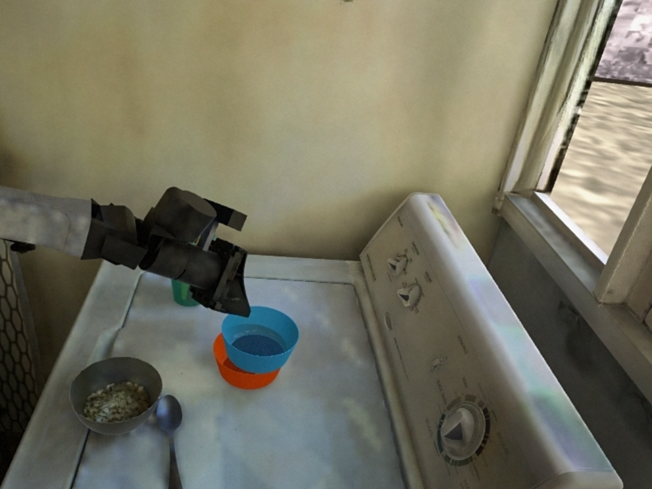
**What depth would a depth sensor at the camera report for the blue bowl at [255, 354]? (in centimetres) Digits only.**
83.6

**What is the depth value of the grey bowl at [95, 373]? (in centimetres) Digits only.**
76.1

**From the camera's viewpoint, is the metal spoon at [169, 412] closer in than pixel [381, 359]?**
Yes.

